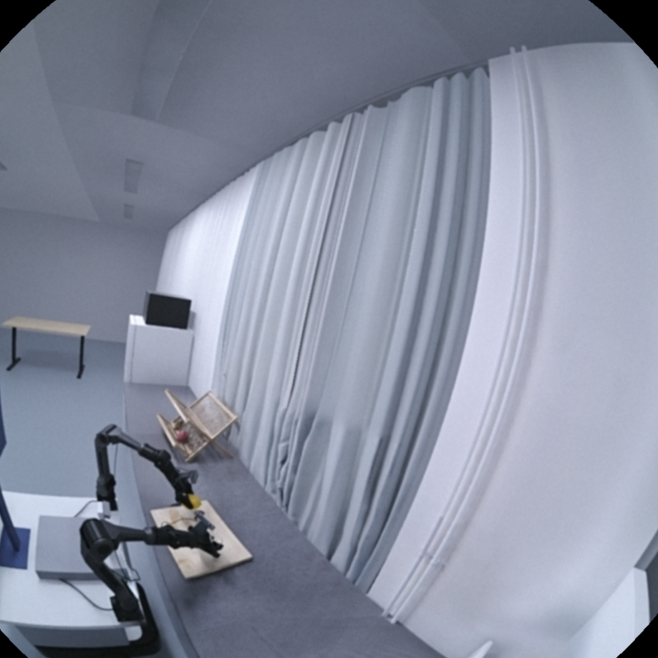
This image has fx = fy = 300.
How far does the spot at pixel 188,607 sit from the dish rack at 190,454? In millimetres, please. Answer: Measured point to point, the dish rack at 190,454 and the spot at pixel 188,607 are 920 millimeters apart.
which of the spot at pixel 239,544 and the dish rack at 190,454 does the camera see from farther away Answer: Of the spot at pixel 239,544 and the dish rack at 190,454, the one with the larger depth is the dish rack at 190,454.
Tell me the distance between the spot at pixel 217,584 and the spot at pixel 185,361. In millimetres, please. Answer: The Euclidean distance from the spot at pixel 217,584 to the spot at pixel 185,361 measures 2126 millimeters.
The spot at pixel 175,411 and the spot at pixel 313,606: which of them is farther from the lens? Answer: Comparing the spot at pixel 313,606 and the spot at pixel 175,411, the more distant object is the spot at pixel 175,411.
Tell me which of the spot at pixel 206,510 and the spot at pixel 188,607 sits nearer to the lens. Answer: Between the spot at pixel 206,510 and the spot at pixel 188,607, the one more in the foreground is the spot at pixel 188,607.
What is the Euclidean distance between the spot at pixel 175,411 and the spot at pixel 313,606? In millimetres, please. Answer: The real-world distance between the spot at pixel 175,411 and the spot at pixel 313,606 is approximately 1698 millimeters.
Do you think the spot at pixel 217,584 or the spot at pixel 185,361 is closer to the camera? Answer: Of the spot at pixel 217,584 and the spot at pixel 185,361, the one in front from the camera's view is the spot at pixel 217,584.
